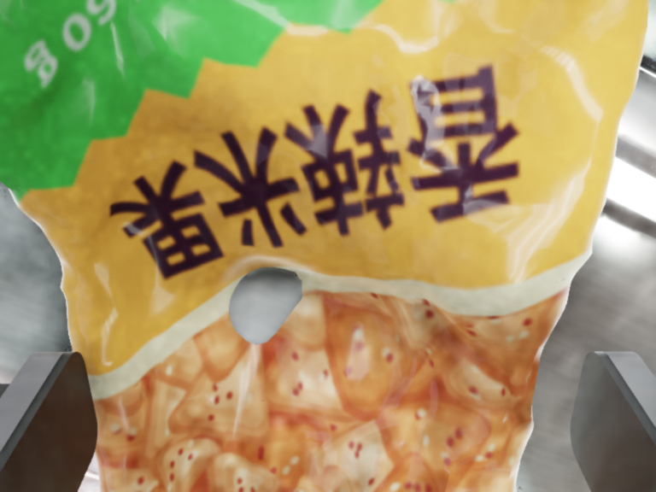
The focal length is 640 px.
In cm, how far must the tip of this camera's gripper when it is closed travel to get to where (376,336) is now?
1.1

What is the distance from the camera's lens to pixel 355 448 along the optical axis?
0.128 metres

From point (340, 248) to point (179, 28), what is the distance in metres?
0.042

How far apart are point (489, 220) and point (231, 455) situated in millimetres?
78

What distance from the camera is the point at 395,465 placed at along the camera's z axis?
4.88 inches

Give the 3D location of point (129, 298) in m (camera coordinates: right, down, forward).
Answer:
(-0.035, 0.009, 0.111)

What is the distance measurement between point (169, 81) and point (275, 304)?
50 millimetres

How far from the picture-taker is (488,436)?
0.111 m

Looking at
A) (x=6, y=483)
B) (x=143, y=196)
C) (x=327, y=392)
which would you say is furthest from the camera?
(x=327, y=392)

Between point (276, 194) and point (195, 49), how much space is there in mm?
26

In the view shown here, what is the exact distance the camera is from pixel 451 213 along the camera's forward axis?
0.308ft

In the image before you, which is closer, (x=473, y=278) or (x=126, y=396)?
(x=473, y=278)

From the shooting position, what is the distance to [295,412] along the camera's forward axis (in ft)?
0.430

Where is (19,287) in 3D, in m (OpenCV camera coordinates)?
(-0.060, 0.008, 0.124)

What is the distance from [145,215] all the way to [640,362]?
84mm

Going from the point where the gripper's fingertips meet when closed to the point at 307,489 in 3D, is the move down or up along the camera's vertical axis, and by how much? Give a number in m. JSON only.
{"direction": "down", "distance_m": 0.030}

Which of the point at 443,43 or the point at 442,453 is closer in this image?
the point at 443,43

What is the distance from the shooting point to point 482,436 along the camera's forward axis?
0.112 meters

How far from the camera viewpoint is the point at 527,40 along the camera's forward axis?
0.080m

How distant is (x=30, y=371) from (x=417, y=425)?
0.226 ft

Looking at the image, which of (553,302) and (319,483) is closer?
(553,302)

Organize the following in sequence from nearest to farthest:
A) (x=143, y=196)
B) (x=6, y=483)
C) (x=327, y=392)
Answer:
(x=6, y=483) < (x=143, y=196) < (x=327, y=392)

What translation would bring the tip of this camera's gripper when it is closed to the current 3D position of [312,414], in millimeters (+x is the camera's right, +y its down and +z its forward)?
(-4, 11, 13)

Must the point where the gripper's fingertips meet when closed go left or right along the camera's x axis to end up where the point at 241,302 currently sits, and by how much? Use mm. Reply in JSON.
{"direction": "left", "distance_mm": 18}

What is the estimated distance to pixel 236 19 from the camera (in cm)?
8.8

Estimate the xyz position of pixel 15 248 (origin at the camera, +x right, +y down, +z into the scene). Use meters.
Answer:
(-0.059, 0.001, 0.120)

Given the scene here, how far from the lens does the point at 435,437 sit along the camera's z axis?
118mm
